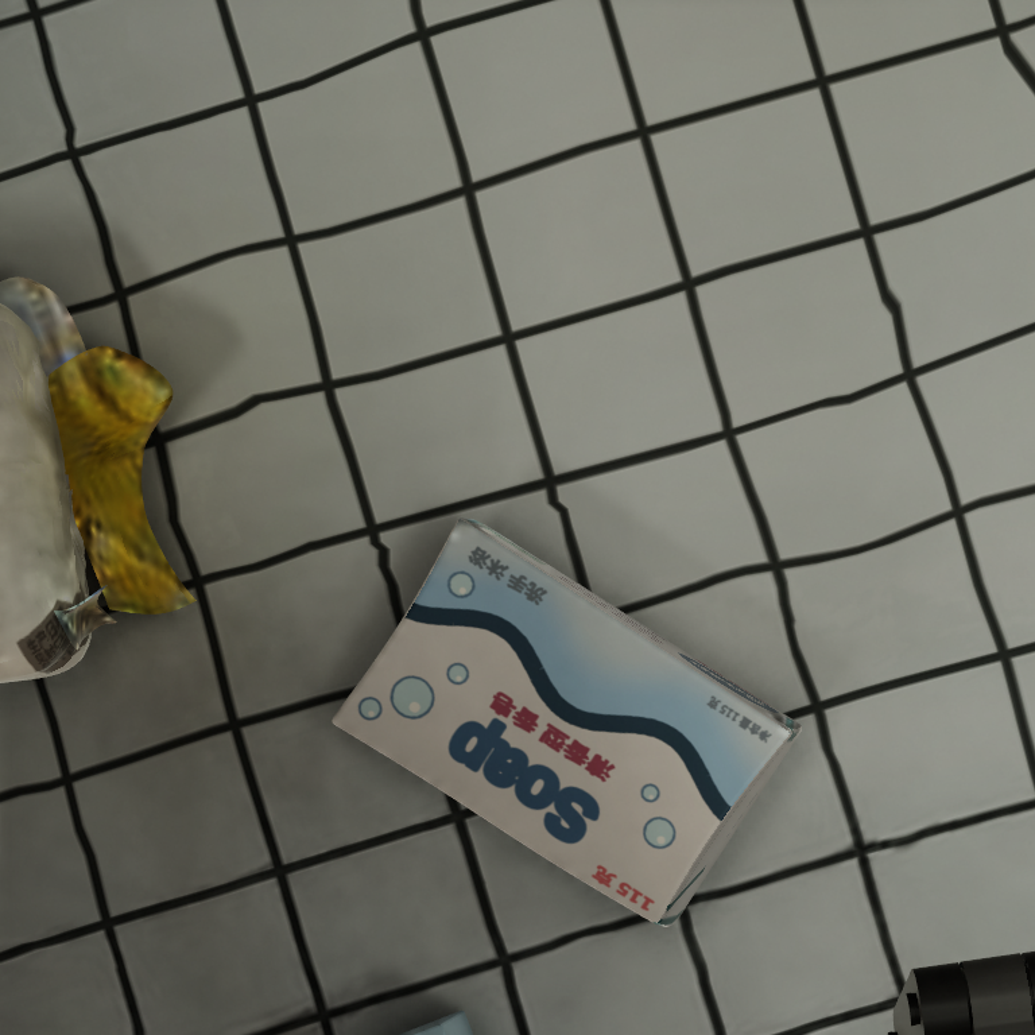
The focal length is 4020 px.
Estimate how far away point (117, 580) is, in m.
1.02
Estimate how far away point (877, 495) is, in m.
1.01
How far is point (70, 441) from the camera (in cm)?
100.5
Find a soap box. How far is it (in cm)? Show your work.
Location: (604, 786)
Edges: (401, 619), (735, 831)
Size in the image = sqrt((735 - 401)^2 + (831 - 619)^2) = 396 px
True size ≈ 9.7 cm
Depth = focal length * true size / size in the image = 4020 * 9.7 / 396 = 98.5 cm
